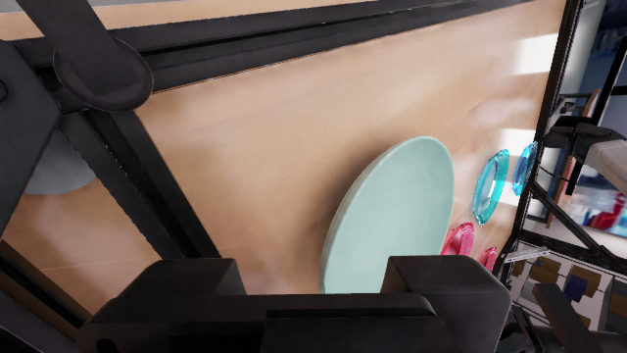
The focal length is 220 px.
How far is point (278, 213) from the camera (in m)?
0.148
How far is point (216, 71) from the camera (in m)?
0.088
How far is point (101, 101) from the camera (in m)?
0.062
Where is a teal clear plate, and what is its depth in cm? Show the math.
Position in the image: (492, 189)
Endpoints: (477, 222), (502, 150)
Apparent size = √((502 - 477)² + (222 - 150)²) = 76 px
Physical size ≈ 15.1 cm
Depth = focal length × physical size / apparent size = 220 × 15.1 / 76 = 43.7 cm
